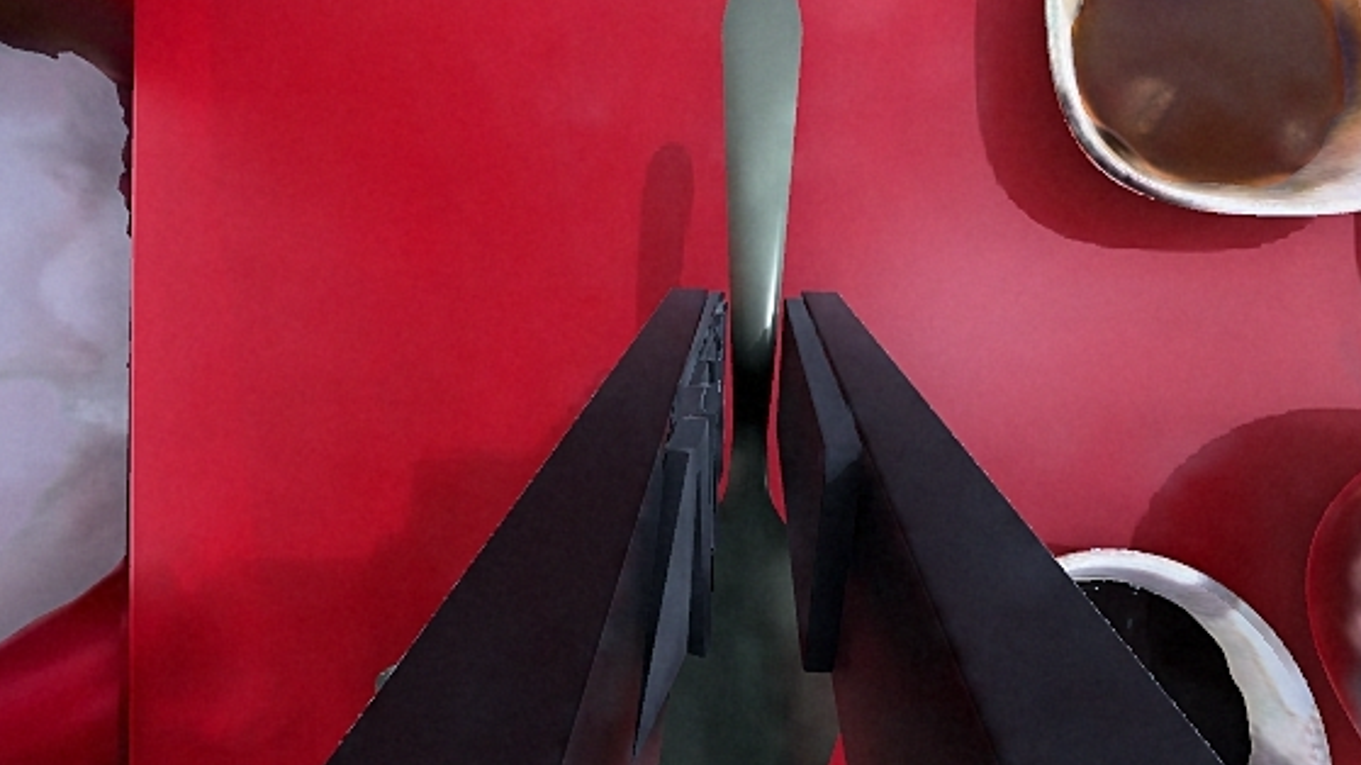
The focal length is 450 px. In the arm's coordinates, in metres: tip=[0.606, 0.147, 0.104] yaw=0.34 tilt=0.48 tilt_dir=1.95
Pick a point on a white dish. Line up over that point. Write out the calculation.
White dish: pixel (1340, 18)
Going straight down, the gripper lands at: (750, 375)
Error right in the picture ≈ 0.175 m
Error up in the picture ≈ 0.111 m
Picture right, in the arm's axes = (cos(yaw), sin(yaw)) = (cos(0.34), sin(0.34)) = (0.943, 0.333)
Picture up, in the arm's axes = (-sin(yaw), cos(yaw)) = (-0.333, 0.943)
Move = error right × picture right + error up × picture up = 0.175 × (0.943, 0.333) + 0.111 × (-0.333, 0.943) = (0.128, 0.163) m
New position = tip + move = (0.606, 0.147) + (0.128, 0.163) = (0.734, 0.310) m
Length of the move = √(0.128² + 0.163²) = 0.207 m
Lined up to begin with (within 0.02 m)? 0.207 ≥ 0.02, so no
